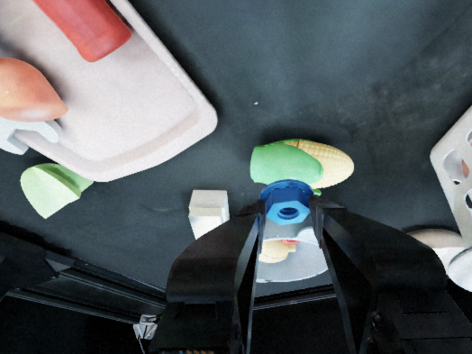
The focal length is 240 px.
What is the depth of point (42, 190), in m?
0.209
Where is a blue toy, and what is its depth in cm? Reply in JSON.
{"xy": [292, 198], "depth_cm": 13.6}
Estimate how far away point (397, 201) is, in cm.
28.0
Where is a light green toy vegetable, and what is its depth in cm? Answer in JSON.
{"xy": [66, 186], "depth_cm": 21.0}
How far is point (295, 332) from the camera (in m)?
0.476
